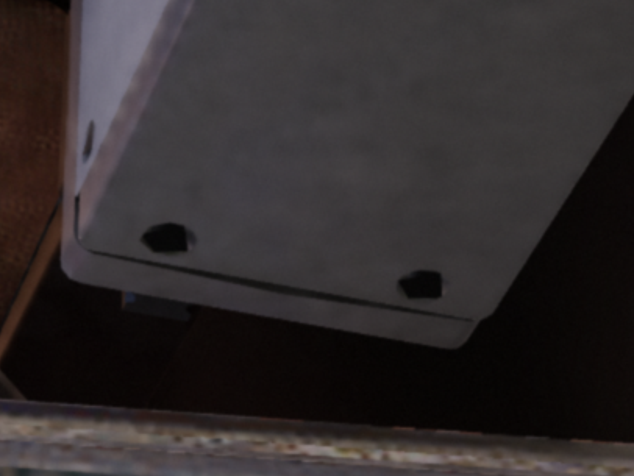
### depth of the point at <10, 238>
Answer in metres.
0.497 meters

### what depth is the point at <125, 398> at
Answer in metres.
0.479 meters

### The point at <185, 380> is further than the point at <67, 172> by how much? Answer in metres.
0.125 meters

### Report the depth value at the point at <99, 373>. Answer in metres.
0.473 meters

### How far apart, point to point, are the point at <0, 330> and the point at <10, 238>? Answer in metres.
0.023 meters

